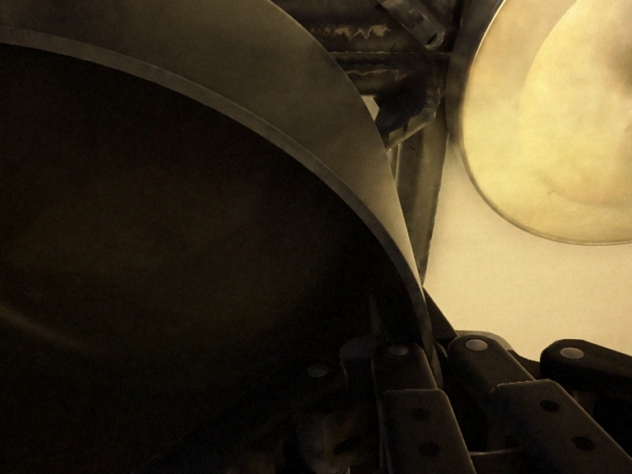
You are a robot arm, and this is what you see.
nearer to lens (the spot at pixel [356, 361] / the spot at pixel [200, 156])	spot at pixel [356, 361]
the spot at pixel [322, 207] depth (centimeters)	21.1
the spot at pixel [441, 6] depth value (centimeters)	21.5
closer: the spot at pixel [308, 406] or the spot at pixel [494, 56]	spot at pixel [308, 406]
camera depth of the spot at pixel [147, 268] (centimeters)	22.8
